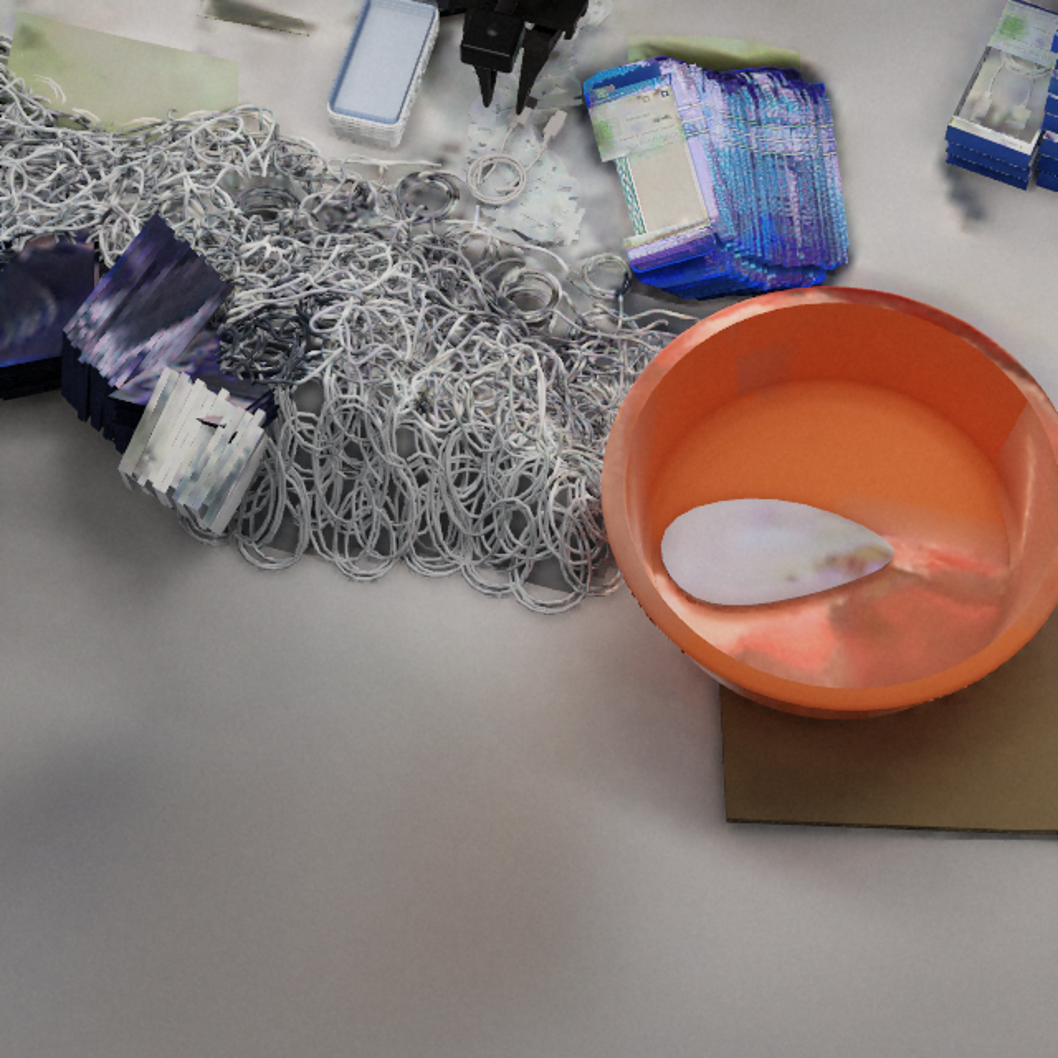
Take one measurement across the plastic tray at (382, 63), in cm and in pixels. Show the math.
Actual size ≈ 6.4 cm
Edge pixels: (347, 41), (418, 66)
Size in pixels = √((418 - 347)² + (66 - 41)²) = 75 px
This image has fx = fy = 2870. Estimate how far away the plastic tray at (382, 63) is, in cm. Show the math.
Depth = focal length × actual size / size in pixels = 2870 × 6.4 / 75 = 244.9 cm
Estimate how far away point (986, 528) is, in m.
2.192
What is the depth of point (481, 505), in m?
2.189
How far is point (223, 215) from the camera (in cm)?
233.2
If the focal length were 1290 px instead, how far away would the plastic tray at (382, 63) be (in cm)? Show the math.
Depth = focal length × actual size / size in pixels = 1290 × 6.4 / 75 = 110.1 cm
